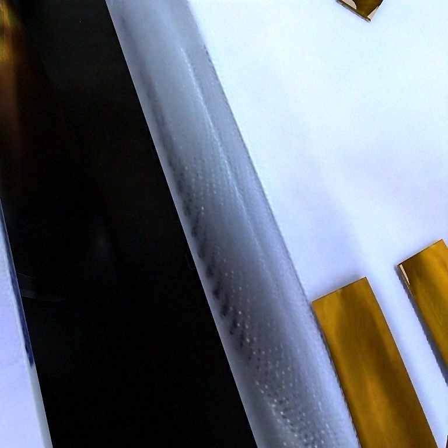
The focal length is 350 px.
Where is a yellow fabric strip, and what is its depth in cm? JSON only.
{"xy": [385, 375], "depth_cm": 16.5}
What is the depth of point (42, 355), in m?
0.819
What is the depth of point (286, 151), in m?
0.196
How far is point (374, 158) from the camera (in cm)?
20.3
